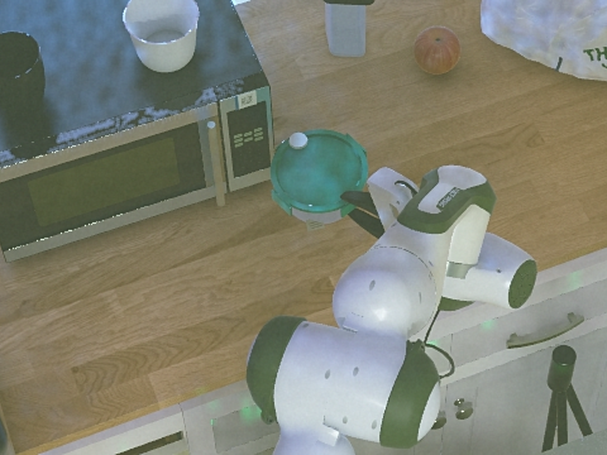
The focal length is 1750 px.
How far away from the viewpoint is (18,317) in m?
2.59

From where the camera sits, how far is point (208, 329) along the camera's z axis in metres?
2.58

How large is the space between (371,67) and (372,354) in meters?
1.02

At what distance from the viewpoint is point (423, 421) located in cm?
187.8

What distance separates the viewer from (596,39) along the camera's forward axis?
2.71m

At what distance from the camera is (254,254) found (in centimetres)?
264.2

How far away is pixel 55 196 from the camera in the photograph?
2.54 metres

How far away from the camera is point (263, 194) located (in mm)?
2701

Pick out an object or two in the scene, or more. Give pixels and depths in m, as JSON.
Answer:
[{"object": "apple", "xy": [439, 54], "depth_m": 2.758}, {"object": "drawer", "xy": [560, 321], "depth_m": 2.769}, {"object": "black mug", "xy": [23, 92], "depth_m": 2.417}, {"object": "white mug", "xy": [171, 39], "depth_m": 2.536}]

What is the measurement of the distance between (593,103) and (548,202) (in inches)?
8.14

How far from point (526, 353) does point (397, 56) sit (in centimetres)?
52.3

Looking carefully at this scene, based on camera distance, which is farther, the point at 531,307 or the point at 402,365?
the point at 531,307

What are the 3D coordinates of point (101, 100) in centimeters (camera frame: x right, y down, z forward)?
(-28.6, -18.0, 248.6)

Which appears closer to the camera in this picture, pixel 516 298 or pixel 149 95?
pixel 516 298

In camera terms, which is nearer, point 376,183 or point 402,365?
point 402,365

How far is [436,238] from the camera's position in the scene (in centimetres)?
206.6

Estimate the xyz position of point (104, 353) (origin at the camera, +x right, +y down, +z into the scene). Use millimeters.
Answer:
(-291, 184, 2558)

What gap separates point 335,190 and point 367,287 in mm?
614
